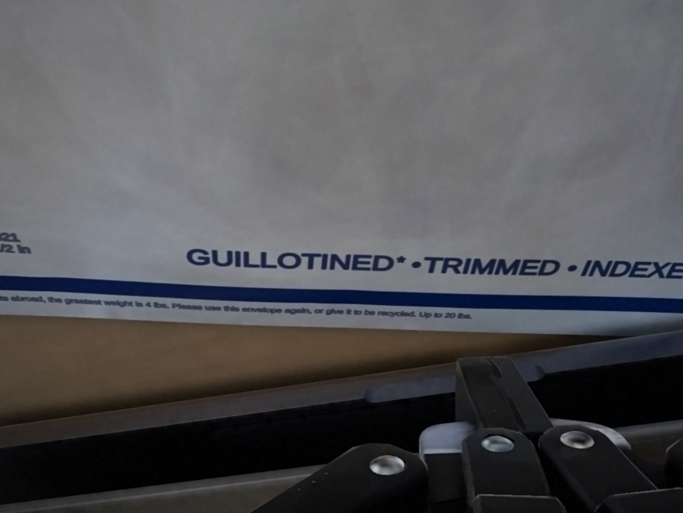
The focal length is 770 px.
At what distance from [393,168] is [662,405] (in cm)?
12.1

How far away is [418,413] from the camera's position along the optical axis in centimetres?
24.0

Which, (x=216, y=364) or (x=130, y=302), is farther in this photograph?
(x=216, y=364)

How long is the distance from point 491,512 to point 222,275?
0.129 metres

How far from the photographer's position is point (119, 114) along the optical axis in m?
0.177

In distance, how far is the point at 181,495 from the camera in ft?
0.745

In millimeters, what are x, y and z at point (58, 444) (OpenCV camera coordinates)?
(-93, 62, 249)

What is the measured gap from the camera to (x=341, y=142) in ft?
0.603

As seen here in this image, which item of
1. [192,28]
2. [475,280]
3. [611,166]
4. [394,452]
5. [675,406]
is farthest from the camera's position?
[675,406]

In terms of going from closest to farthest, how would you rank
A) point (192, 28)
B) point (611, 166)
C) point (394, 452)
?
point (394, 452) < point (192, 28) < point (611, 166)

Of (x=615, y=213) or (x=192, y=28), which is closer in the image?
(x=192, y=28)

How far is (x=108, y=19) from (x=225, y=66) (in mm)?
26

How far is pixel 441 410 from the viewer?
0.240 meters

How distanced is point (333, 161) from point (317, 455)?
0.373ft

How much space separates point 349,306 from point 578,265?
0.066 m

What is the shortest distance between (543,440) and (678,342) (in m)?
0.121

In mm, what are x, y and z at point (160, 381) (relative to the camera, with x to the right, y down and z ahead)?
(-60, 41, 252)

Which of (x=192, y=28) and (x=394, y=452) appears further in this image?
(x=192, y=28)

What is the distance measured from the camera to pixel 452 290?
0.720 feet

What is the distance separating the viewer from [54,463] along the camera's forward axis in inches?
10.13

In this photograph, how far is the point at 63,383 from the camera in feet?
0.827

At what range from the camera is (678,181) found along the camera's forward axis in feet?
0.641

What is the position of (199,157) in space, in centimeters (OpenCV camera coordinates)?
(-3.4, -2.4, 18.5)
